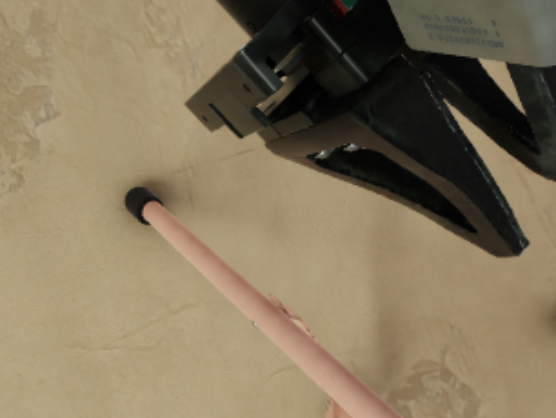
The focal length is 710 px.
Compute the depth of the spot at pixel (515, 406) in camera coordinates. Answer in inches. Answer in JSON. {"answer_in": 20.2}
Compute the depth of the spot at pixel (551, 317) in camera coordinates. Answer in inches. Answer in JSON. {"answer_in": 20.5}
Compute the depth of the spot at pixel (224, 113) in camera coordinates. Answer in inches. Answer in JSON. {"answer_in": 7.7}
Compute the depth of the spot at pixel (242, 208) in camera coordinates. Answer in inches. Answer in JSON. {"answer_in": 18.5}
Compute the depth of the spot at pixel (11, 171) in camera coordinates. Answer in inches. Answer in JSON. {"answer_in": 17.2}
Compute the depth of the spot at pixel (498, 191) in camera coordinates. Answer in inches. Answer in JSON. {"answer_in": 7.9}
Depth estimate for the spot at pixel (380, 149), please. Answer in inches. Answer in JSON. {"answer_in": 7.2}
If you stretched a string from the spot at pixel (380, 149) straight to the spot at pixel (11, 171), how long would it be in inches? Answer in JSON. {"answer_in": 12.6}
